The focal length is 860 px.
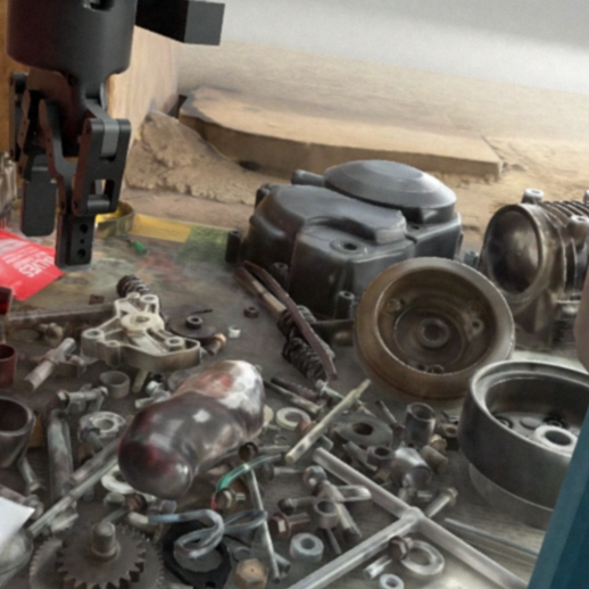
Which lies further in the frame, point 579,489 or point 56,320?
point 56,320

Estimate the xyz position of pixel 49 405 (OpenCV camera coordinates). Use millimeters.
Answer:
(-149, 67, 517)

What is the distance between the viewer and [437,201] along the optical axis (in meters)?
0.796

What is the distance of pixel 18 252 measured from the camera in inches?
27.51

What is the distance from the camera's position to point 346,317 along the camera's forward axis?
2.285 feet

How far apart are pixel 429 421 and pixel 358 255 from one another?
0.181m

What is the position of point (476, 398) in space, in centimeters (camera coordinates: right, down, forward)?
(10.6, 6.0, 51.1)

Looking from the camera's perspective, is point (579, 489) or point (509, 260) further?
point (509, 260)

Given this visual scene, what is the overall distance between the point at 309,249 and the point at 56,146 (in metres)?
0.264

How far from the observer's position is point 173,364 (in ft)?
1.808

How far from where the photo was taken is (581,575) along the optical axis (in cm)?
28.7

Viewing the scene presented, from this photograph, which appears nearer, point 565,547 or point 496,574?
point 565,547

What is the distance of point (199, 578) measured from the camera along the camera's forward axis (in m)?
0.421

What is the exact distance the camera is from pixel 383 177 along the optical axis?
2.628 ft

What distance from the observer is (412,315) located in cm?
64.0

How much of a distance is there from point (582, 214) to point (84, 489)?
47.9 cm

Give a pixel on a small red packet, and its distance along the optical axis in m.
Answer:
[26,268], 0.685 m

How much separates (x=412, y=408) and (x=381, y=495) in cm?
9.4

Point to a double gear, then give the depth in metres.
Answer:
(116, 570), 0.395 metres
